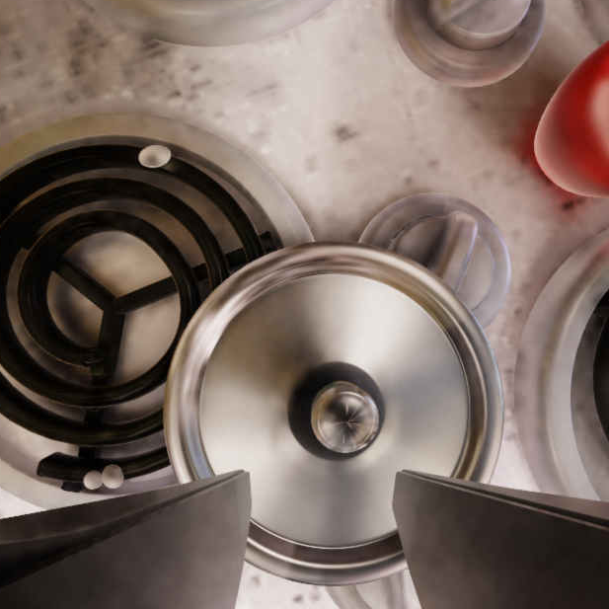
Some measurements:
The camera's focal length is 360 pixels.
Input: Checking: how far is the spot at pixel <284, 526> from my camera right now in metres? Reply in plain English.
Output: In camera coordinates, the spot at pixel <284, 526> has a depth of 0.102 meters.
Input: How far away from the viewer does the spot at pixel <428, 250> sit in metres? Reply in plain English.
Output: Seen from the camera, the spot at pixel <428, 250> lies at a depth of 0.116 meters.
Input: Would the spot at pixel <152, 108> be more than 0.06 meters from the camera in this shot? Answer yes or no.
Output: yes
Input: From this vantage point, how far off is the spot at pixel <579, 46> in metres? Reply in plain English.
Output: The spot at pixel <579, 46> has a depth from the camera of 0.133 meters.
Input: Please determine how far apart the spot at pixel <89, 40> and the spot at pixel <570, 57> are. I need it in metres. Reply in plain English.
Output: A string stretched from the spot at pixel <89, 40> to the spot at pixel <570, 57> would measure 0.174 meters.
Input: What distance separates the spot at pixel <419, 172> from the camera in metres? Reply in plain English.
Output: In this image, the depth of the spot at pixel <419, 172> is roughly 0.129 meters.
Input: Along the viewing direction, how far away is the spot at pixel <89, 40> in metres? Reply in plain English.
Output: The camera is separated from the spot at pixel <89, 40> by 0.129 meters.
